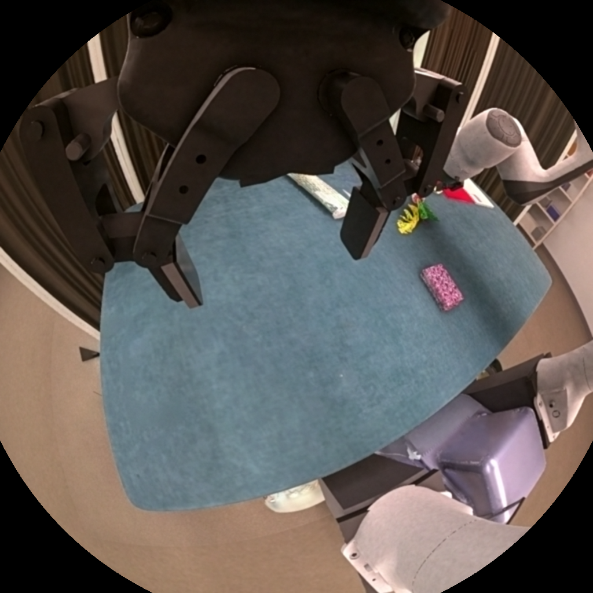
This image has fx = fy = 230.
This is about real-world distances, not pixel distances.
The direct distance between the spot at <332, 393> and the spot at <534, 361> works out to 58.9 cm.
The spot at <248, 255> appears at a camera distance of 41.2 cm.
Of the spot at <134, 328> and the spot at <138, 440>, the more distant from the viewpoint is the spot at <134, 328>.
From the spot at <134, 328> to the spot at <248, 255> it is 25.1 cm.
A straight line from the spot at <138, 440> to the spot at <186, 229> would be 41.7 cm long.
Seen from the camera, the spot at <534, 361> lies at a depth of 34.9 cm.
Judging by eye, the spot at <332, 393> is 30.0 cm from the camera.
